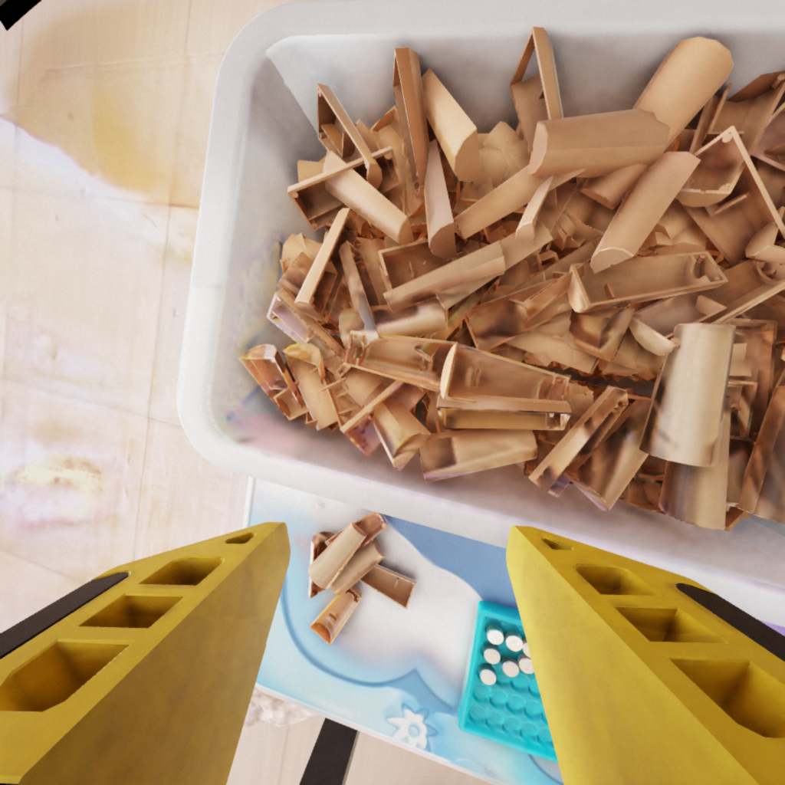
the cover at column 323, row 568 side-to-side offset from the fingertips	left: 5.5 cm
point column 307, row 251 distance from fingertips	14.3 cm
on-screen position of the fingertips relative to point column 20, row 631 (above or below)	above
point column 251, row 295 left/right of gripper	left
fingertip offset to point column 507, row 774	right: 8.3 cm, down: 27.9 cm, forward: 4.8 cm
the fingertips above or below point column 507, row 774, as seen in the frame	above
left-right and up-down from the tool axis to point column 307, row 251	left: 4.9 cm, up: 8.0 cm
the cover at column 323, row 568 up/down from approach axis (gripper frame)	down: 13.1 cm
